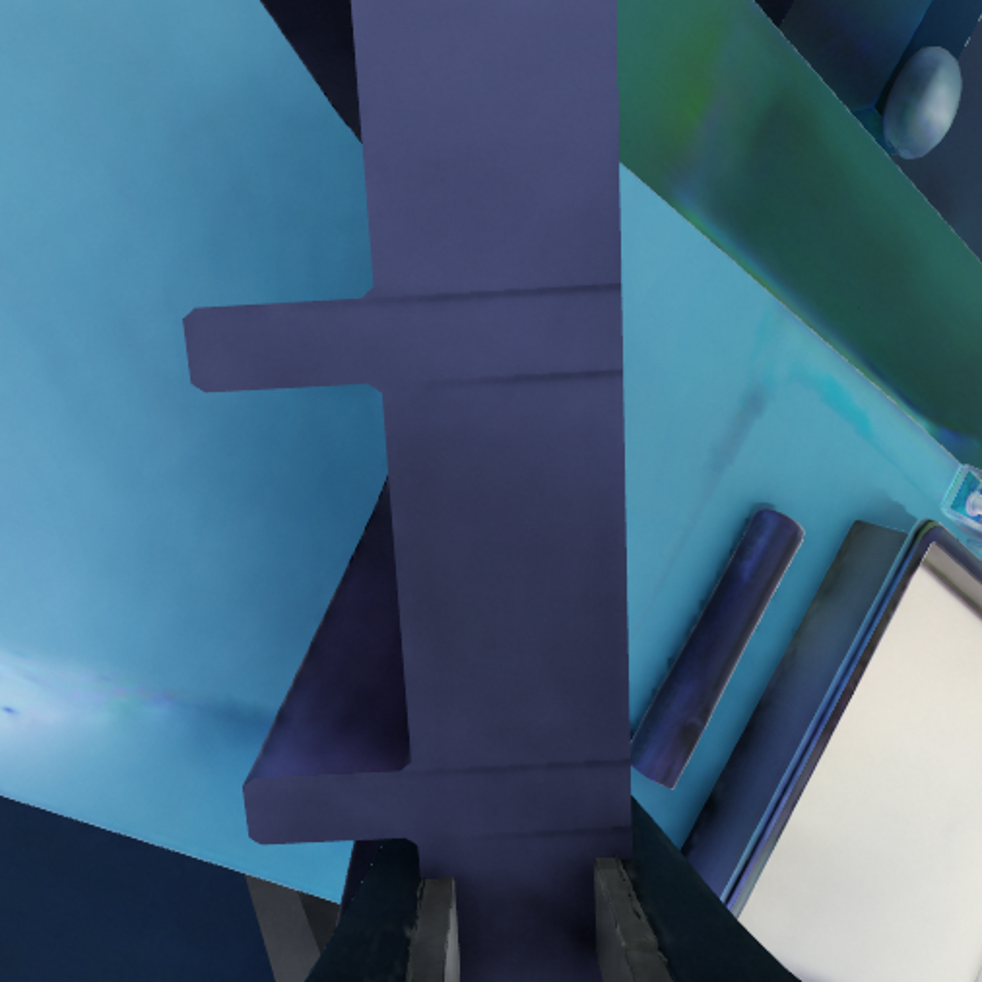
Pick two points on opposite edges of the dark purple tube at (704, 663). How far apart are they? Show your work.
Real size ≈ 17.7 cm
Edge pixels: (646, 776), (783, 514)
Size in pixels = √((783 − 646)² + (776 − 514)²) = 296 px
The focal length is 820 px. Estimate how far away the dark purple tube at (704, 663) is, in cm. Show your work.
Distance from the camera = focal length × real size ÷ size in pixels = 820 × 17.7 ÷ 296 = 49.0 cm
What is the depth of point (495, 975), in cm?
7.2
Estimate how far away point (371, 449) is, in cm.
41.1
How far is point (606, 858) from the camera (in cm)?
6.9
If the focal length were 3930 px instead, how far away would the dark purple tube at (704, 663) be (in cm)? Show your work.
Distance from the camera = focal length × real size ÷ size in pixels = 3930 × 17.7 ÷ 296 = 235.0 cm
